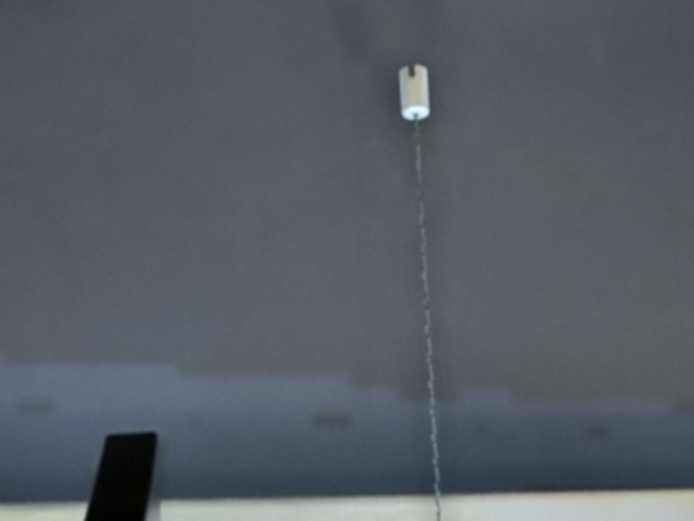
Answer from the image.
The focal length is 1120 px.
At what distance from the camera does the spot at (384,226) appear (inches)? Just the number.
Answer:
20.8
What is the depth value of the spot at (217,354) (inches)? Just the number.
Answer:
19.7
If I'm looking through this camera, how far away is the spot at (212,36) (inches)? Just the number.
Answer:
21.7
Now find how far the spot at (212,36) is from the spot at (577,268). Report lengths in inches. Just the number.
Answer:
8.2
